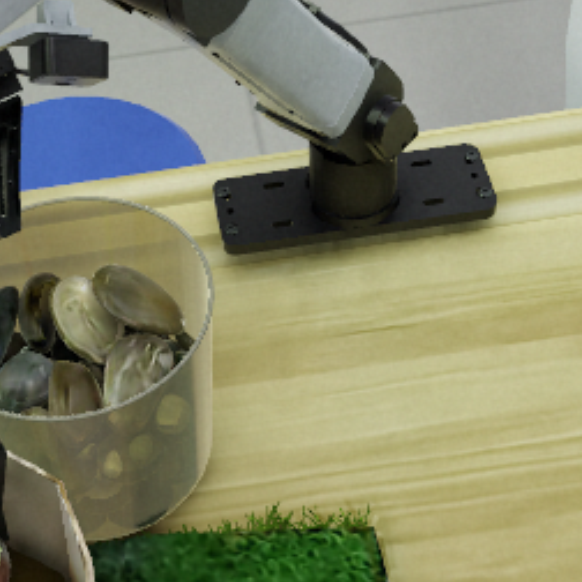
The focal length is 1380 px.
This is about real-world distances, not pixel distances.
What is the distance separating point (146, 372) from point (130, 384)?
0.56 inches

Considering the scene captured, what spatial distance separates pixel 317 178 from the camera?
0.981 m

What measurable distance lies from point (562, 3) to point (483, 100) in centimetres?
27.8

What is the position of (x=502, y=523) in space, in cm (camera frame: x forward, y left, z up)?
(86.3, -13.0, -14.3)

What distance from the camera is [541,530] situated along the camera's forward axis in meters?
0.859

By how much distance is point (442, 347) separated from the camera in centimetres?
95.4

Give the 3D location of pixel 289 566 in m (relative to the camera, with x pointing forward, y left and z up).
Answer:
(0.840, 0.001, -0.168)

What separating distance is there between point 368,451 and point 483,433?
76 millimetres

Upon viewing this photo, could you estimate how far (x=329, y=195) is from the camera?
0.982 meters

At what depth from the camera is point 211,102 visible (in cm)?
223.7

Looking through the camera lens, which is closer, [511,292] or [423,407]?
[423,407]

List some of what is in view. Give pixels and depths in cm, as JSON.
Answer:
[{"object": "olive brown pebble", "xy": [112, 287], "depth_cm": 84.7}, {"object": "flat pebble", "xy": [75, 303], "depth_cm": 84.3}]

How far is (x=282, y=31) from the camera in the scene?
77.9 cm

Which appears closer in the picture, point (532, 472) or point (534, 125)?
point (532, 472)

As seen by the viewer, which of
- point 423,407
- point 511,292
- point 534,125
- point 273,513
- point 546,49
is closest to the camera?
point 273,513

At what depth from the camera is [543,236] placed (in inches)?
40.06

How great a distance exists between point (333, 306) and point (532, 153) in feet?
0.698

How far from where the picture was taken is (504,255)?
3.304ft
